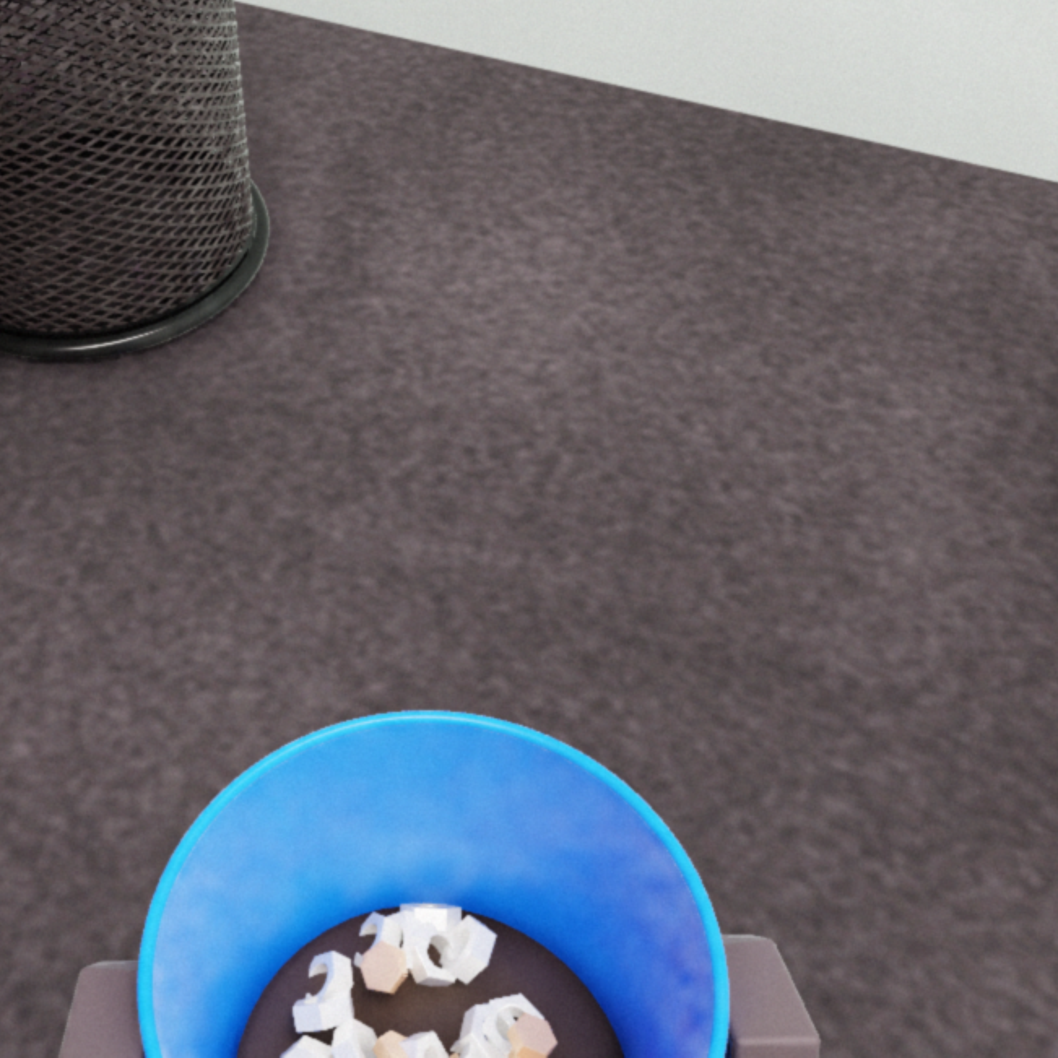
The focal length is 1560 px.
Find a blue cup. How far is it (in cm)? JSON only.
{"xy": [355, 815], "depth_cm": 19.0}
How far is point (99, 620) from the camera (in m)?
0.304
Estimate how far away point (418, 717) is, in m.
0.180
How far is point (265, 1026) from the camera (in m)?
0.192
